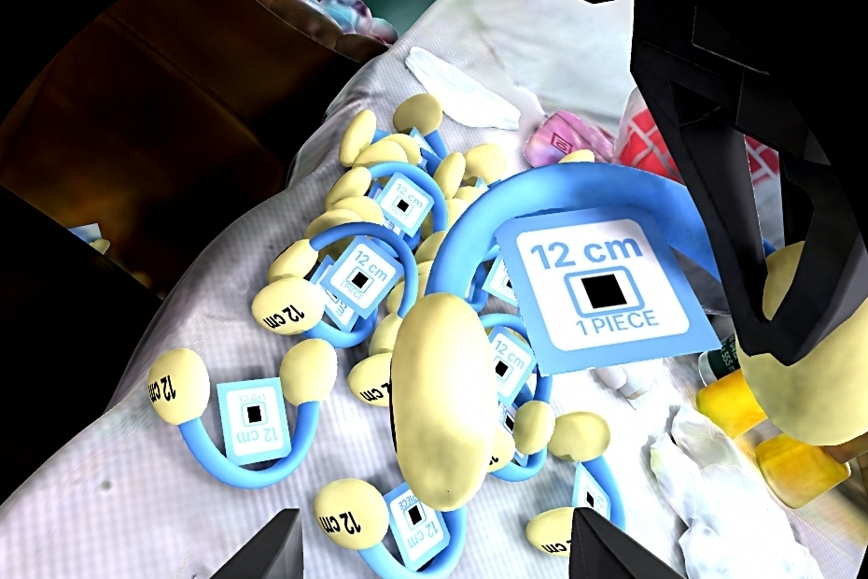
Q1. the depth at the blue curved band at 595,253? Report lengths in m. Reply in plain English.
A1. Close to 0.194 m.

Q2. What planar move lines the claw up with the blue curved band at 595,253, no forward motion? Report lengths in m. Reply in plain English.
A2. Shift it 0.042 m right and 0.022 m up.

Q3. The spot at 749,256: lateral and vertical shift needed to align the TCP? Report lengths in m. Reply in plain English.
A3. Move 0.072 m right and 0.028 m up.

Q4. How far does the spot at 346,217 sit from the gripper fingertips? Report lengths in m. Reply in plain English.
A4. The spot at 346,217 is 0.445 m away.

Q5. Could you tell me how far to the left or right the spot at 135,530 is from the fingers? Report lengths in m. Reply in plain English.
A5. 0.141 m left.

Q6. How far must I push the gripper forward so the fingertips line up with the spot at 749,256? Report lengths in m. Reply in plain English.
A6. 0.058 m more.

